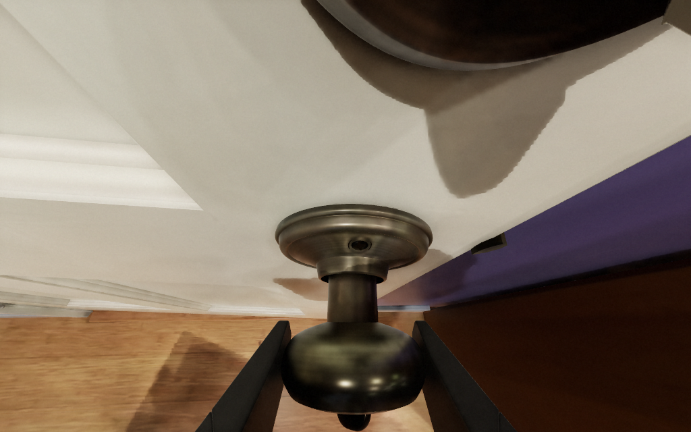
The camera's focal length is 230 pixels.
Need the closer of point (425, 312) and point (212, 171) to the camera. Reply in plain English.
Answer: Looks like point (212, 171).
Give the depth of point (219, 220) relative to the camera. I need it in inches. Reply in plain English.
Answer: 4in from the camera.
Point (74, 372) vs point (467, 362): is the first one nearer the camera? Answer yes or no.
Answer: no
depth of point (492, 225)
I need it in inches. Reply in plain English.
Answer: Maybe 4in.
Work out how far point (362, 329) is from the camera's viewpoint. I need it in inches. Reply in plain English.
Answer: That's 3in.
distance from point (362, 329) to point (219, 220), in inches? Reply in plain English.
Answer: About 3in apart.
